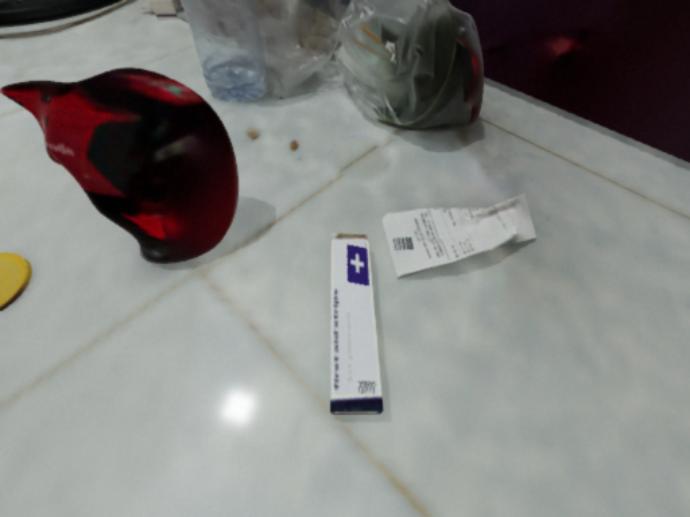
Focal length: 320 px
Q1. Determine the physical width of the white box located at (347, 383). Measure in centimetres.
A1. 3.4 cm

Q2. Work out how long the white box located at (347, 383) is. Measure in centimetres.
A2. 14.3 cm

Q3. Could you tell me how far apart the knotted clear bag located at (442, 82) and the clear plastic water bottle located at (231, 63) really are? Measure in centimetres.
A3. 26.4 cm

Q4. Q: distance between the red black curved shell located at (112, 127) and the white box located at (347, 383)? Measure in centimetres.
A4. 23.4 cm

